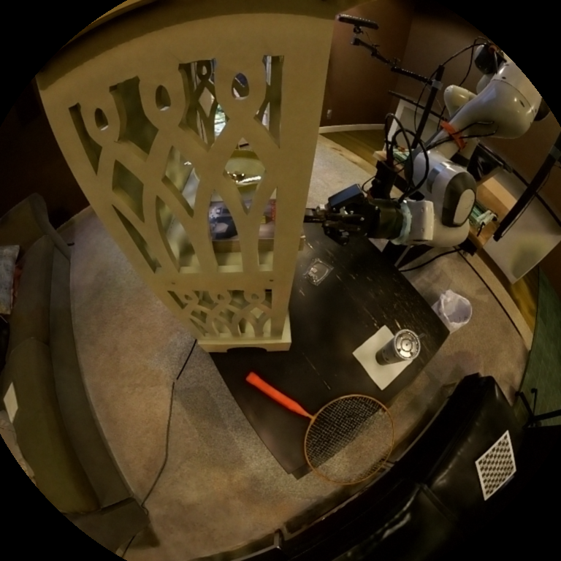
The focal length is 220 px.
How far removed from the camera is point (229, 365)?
0.62 m

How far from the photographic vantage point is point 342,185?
6.017 ft

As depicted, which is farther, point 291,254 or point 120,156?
point 291,254

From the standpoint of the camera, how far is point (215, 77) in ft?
0.32

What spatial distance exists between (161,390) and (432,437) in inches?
50.11

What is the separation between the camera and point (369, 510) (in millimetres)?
432

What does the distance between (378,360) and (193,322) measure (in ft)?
1.84

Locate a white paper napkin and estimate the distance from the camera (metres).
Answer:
[369,359], 0.648 metres

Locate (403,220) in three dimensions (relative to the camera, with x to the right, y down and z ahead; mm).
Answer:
(214, -105, 332)

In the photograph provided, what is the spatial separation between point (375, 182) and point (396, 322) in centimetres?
54.1

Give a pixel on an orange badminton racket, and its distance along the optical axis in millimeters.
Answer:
(292, 405), 549 millimeters

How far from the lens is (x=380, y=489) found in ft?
1.70

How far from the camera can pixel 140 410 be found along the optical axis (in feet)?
2.66

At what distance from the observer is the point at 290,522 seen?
58.4 centimetres

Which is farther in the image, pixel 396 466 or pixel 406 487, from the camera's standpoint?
pixel 396 466

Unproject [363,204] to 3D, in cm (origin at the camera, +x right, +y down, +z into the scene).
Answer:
(13.4, -12.2, 32.5)

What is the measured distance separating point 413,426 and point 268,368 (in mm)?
948

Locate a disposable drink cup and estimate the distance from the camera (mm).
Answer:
(385, 354), 578 mm

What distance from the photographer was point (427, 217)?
0.28m

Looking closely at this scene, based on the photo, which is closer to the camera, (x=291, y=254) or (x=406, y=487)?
(x=291, y=254)

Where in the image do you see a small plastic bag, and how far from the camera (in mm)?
[318, 275], 786 mm
